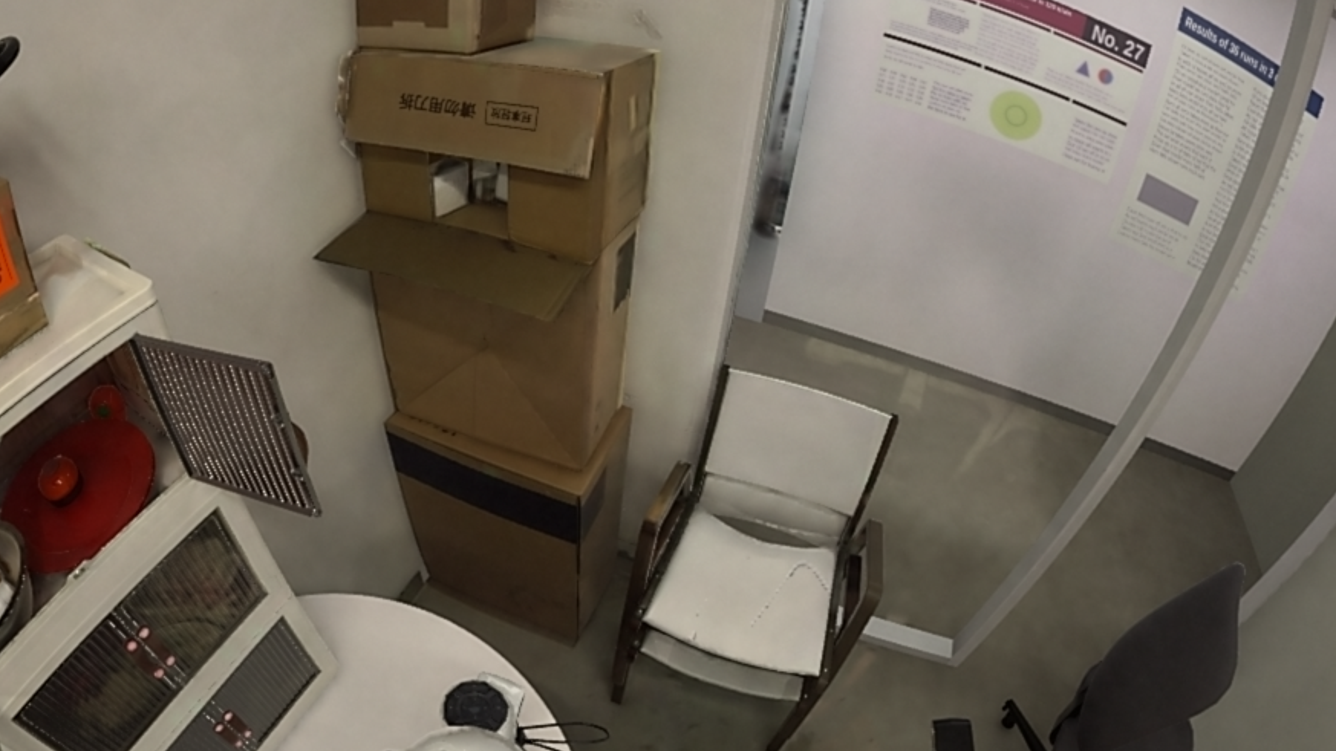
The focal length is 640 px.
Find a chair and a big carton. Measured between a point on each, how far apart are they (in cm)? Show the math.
Chair: at (704, 562), depth ≈ 152.0 cm
Big carton: at (501, 519), depth ≈ 155.8 cm
Difference across the image ≈ 52.0 cm
Depth difference = 155.8 - 152.0 = 3.8 cm
Distance = √(difference across the image² + depth difference²) = √(52.0² + 3.8²) = 52.1 cm
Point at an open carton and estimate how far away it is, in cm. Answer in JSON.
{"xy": [530, 101], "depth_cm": 93.3}
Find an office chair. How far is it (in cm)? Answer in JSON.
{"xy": [1133, 744], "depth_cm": 110.3}
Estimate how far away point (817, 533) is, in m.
1.682
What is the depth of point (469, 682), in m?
0.606
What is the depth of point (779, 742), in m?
1.573
